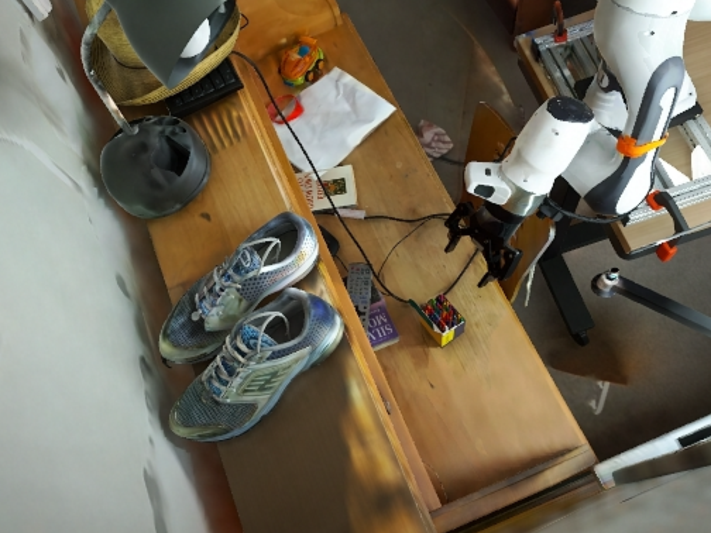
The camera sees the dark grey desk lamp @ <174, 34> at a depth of 61.1 cm.
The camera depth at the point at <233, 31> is 109.2 cm.
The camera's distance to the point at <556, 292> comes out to 189.3 cm.
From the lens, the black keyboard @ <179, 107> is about 101.9 cm away.
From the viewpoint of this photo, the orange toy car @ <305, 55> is 152.7 cm away.
